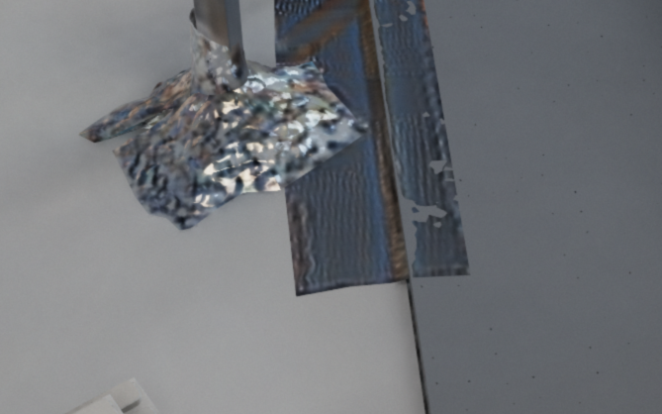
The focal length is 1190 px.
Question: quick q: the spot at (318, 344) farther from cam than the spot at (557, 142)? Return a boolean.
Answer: false

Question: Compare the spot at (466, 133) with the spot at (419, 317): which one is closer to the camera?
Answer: The spot at (419, 317) is the nearer one.

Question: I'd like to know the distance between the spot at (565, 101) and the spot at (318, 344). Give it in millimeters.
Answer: Roughly 119 millimetres.

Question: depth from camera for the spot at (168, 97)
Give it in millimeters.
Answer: It's 374 millimetres away.

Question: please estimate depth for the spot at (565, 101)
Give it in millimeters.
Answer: About 371 millimetres from the camera.

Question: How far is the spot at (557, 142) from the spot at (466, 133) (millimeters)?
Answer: 27 millimetres

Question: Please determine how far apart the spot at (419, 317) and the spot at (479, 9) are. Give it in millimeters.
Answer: roughly 139 millimetres

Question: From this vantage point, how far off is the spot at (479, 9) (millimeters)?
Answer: The depth is 407 millimetres.

